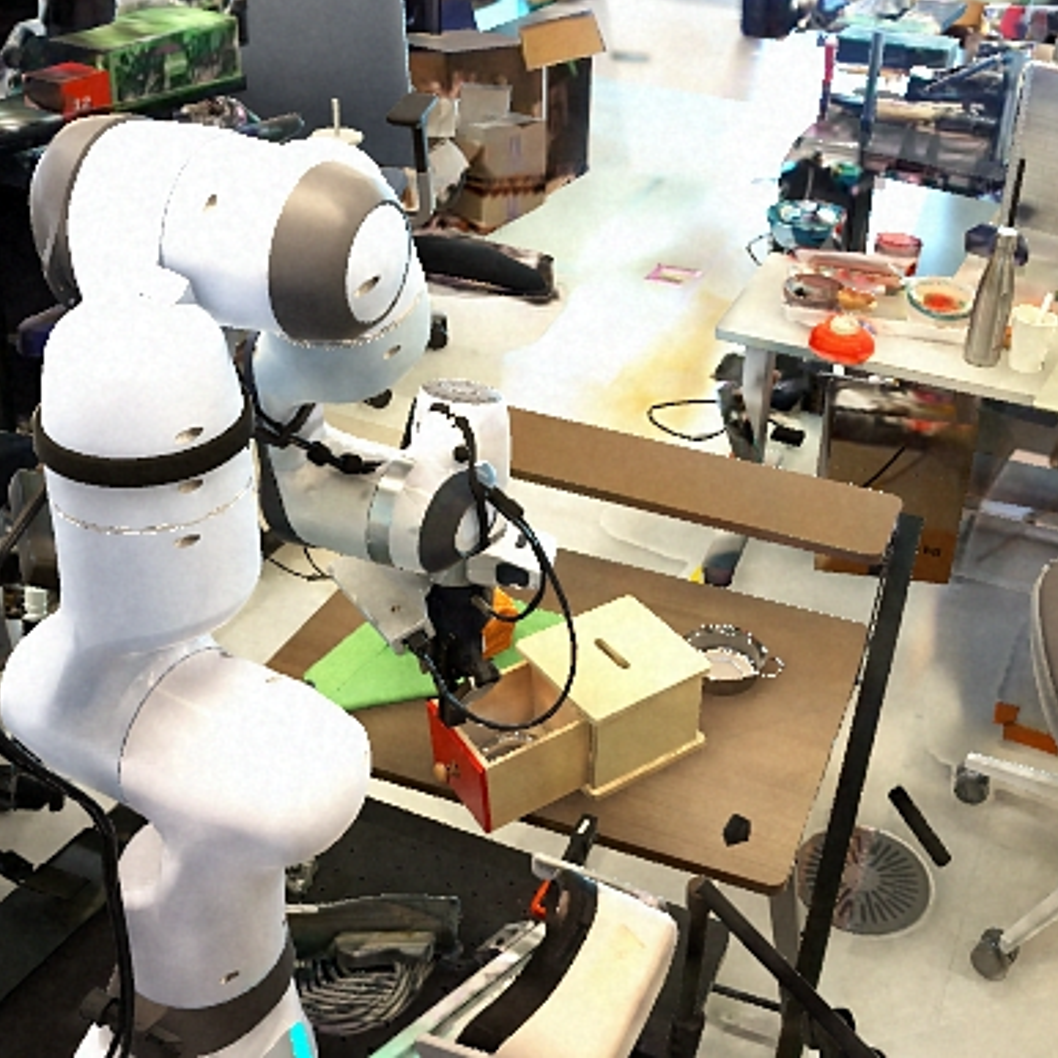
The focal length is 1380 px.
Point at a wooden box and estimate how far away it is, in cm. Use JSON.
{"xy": [623, 678], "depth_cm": 140.7}
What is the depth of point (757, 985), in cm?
206.7
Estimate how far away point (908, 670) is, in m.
2.741
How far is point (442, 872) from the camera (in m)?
1.281
